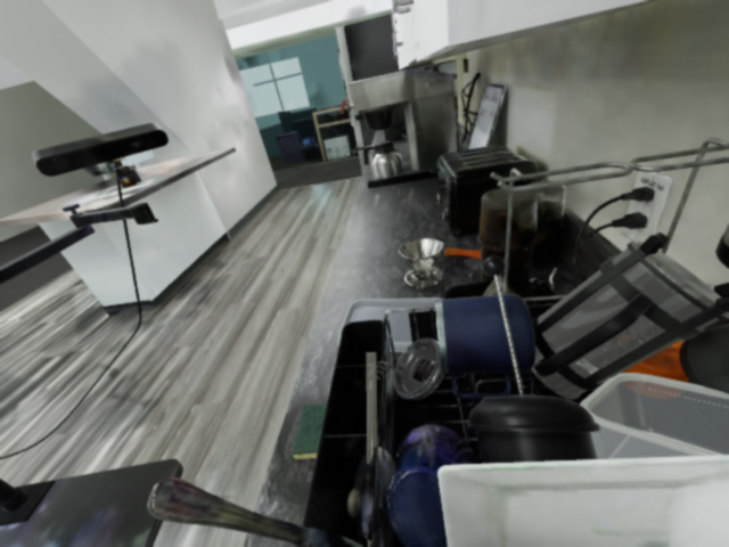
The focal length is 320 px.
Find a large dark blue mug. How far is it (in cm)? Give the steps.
Pixel: (463, 318)
Edges: (468, 297), (481, 398)
Size in pixels = √((481 − 468)² + (398 − 297)²) = 102 px
Real size ≈ 11.9 cm
Depth = focal length × real size / size in pixels = 320 × 11.9 / 102 = 37.3 cm
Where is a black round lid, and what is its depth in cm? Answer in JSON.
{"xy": [506, 425], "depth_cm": 24.5}
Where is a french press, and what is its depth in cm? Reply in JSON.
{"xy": [666, 298], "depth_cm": 28.5}
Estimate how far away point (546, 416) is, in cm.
23.7
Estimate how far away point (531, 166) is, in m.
0.83
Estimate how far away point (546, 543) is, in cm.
22.6
